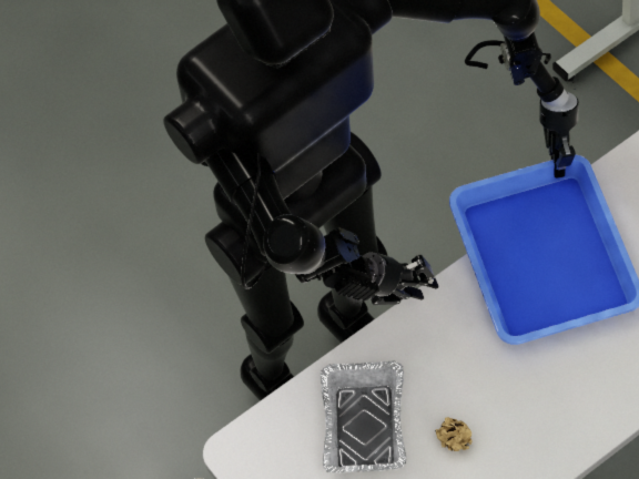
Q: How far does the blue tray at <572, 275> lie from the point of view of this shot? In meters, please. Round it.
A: ~3.9 m.
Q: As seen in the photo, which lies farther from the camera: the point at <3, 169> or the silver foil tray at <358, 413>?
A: The point at <3, 169>.
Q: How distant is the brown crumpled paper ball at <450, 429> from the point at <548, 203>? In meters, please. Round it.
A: ~0.5 m.
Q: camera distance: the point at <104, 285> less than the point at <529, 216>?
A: No.
